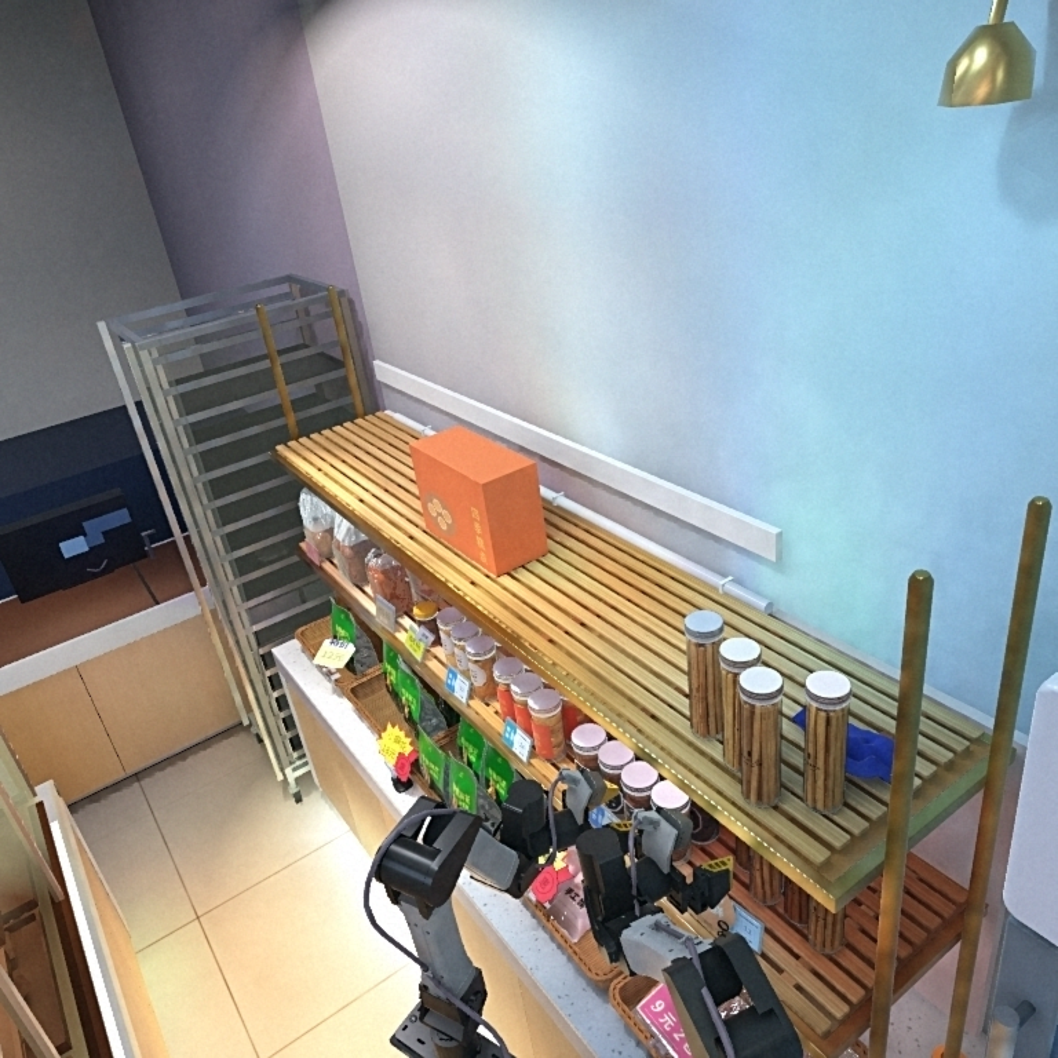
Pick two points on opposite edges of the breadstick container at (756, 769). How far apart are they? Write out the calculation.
Real size ≈ 5.1 cm
Edges: (741, 751), (781, 751)
Size in the image = 781 - 741 = 40 px
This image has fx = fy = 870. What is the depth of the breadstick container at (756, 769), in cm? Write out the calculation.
Distance = focal length × real size / size in the image = 870 × 5.1 / 40 = 110.9 cm
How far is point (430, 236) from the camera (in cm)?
218.8
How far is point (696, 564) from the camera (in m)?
1.72
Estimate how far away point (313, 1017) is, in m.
2.51
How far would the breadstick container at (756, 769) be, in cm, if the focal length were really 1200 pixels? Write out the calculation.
Distance = focal length × real size / size in the image = 1200 × 5.1 / 40 = 153.0 cm
